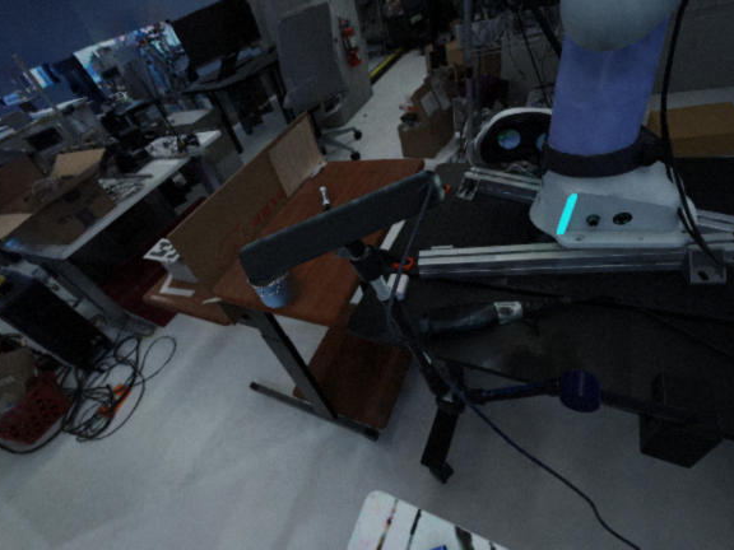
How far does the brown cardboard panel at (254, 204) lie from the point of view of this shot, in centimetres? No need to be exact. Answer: 91 centimeters.
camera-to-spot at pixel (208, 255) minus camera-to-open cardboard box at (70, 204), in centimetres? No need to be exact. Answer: -67 centimeters.
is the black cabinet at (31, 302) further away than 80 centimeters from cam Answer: Yes.
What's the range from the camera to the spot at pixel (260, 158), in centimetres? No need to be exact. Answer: 91 centimeters.
